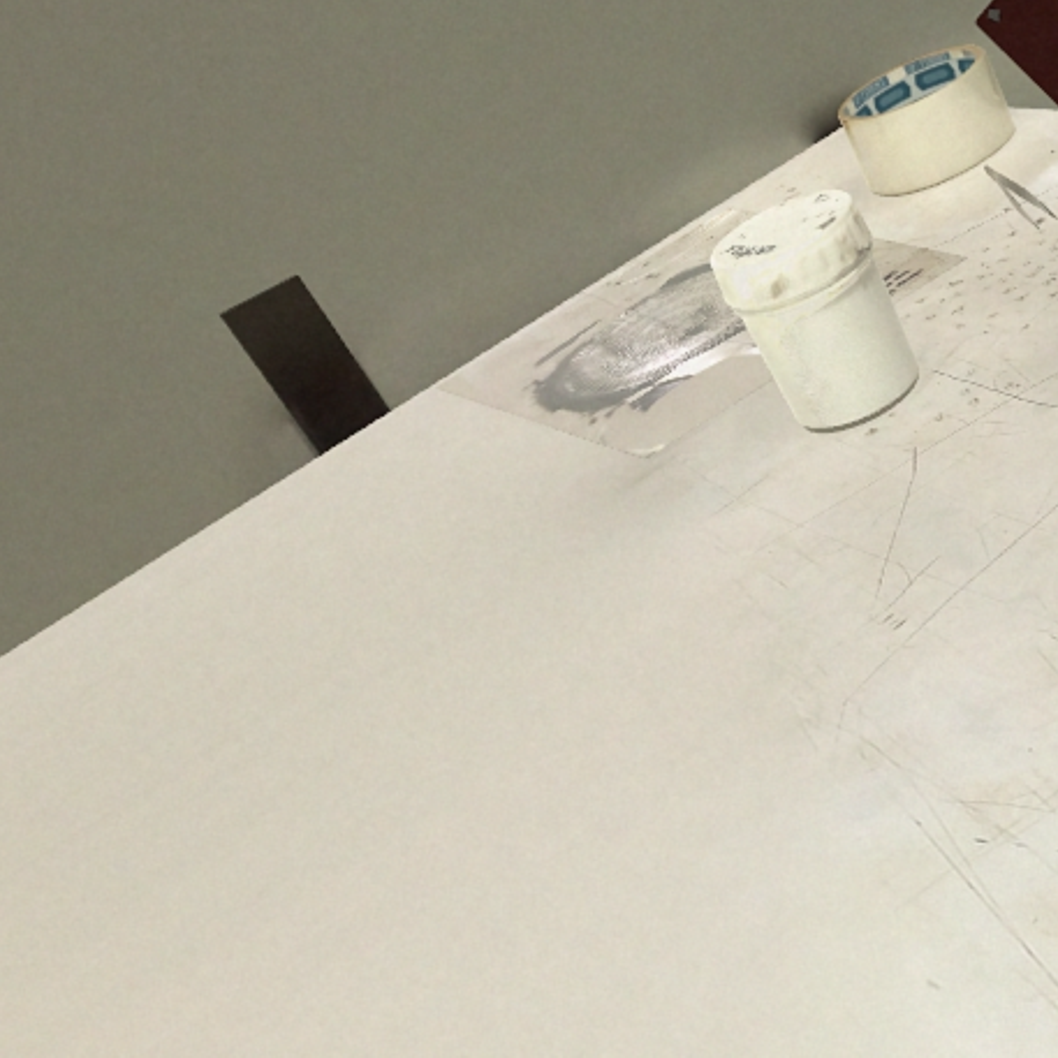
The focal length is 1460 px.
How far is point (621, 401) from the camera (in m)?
0.793
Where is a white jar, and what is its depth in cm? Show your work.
Location: (836, 341)
Opposite edges: (773, 378), (900, 317)
Size in the image = sqrt((900 - 773)**2 + (378 - 317)**2) = 141 px
True size ~ 6.0 cm
Distance from the camera = focal length * true size / size in the image = 1460 * 6.0 / 141 = 62.1 cm
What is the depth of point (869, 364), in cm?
61.7
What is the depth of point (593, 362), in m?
0.874
